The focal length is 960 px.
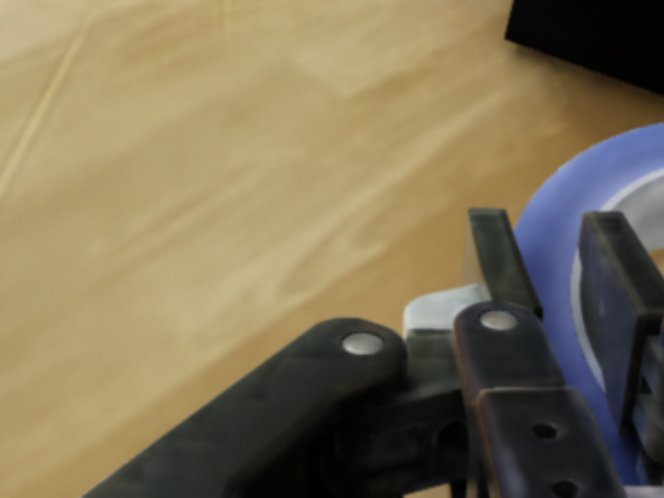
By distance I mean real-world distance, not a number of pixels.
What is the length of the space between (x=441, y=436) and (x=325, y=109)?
0.196m

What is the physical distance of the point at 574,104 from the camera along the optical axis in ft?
1.051

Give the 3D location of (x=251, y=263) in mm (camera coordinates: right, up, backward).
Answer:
(-22, -4, -270)

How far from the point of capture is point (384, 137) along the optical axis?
1.000 feet

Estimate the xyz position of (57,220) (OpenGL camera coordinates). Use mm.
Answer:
(-77, 8, -275)

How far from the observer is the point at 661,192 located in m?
0.187

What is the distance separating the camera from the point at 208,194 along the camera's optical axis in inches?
11.22

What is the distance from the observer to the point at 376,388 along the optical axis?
0.117 metres

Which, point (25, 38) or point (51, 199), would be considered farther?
point (25, 38)

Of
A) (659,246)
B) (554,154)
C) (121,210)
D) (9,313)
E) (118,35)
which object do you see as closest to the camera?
(659,246)

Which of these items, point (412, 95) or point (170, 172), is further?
point (412, 95)

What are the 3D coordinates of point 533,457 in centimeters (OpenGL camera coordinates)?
(2.0, -2.1, -9.4)

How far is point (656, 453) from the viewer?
0.132 meters

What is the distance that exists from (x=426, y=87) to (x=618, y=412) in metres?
0.194

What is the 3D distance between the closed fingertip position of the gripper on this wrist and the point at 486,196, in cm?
12.1

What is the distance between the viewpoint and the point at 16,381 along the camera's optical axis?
242 mm

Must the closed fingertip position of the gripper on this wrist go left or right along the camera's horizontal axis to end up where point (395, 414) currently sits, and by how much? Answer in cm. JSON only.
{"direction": "left", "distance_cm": 2.9}

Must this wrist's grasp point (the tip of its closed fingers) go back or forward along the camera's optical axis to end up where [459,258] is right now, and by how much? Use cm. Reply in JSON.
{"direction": "forward", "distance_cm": 10.3}

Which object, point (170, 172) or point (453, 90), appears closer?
point (170, 172)

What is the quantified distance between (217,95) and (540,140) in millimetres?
105

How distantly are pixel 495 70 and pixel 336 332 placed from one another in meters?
0.225

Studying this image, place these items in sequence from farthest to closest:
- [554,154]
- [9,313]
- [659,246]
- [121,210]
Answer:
1. [554,154]
2. [121,210]
3. [9,313]
4. [659,246]

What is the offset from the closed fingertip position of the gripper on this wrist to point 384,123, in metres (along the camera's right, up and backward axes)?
(-0.020, 0.043, -0.137)

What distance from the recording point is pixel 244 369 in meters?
0.248

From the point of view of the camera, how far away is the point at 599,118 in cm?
31.7

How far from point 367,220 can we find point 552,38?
3.95 inches

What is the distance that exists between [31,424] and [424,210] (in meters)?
0.125
